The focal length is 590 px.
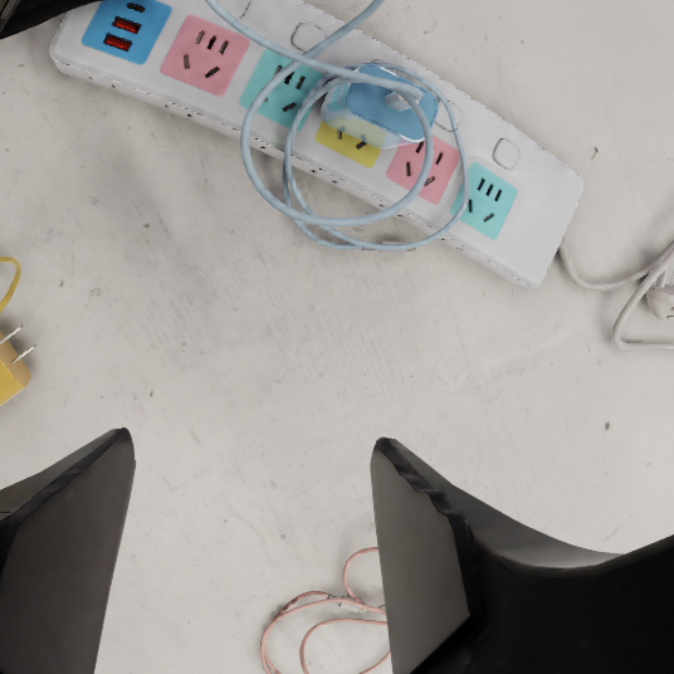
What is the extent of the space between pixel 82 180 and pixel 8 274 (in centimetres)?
6.5

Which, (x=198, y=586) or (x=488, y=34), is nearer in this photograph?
(x=488, y=34)

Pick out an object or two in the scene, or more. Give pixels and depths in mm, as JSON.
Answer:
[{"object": "pink cable", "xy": [353, 604], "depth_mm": 382}, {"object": "white power cord", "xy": [669, 307], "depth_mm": 392}]

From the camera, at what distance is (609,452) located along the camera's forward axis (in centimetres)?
44.2

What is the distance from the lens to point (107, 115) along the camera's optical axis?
11.28 inches

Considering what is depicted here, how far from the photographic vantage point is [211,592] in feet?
1.21

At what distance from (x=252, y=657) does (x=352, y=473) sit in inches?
6.49

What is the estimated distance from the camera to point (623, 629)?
0.142 ft

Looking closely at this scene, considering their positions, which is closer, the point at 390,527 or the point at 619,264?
the point at 390,527

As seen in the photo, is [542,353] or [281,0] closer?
[281,0]

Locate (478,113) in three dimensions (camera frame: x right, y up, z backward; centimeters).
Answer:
(7.9, 12.6, -31.3)

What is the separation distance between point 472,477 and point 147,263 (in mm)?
260

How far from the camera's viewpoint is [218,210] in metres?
0.32

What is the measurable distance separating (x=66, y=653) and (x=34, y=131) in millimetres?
275

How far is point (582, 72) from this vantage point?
35.9 cm

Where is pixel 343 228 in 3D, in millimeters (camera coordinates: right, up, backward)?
(4, 63, -339)

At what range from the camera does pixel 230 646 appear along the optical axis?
0.38 m

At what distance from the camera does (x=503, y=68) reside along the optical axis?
0.34 m
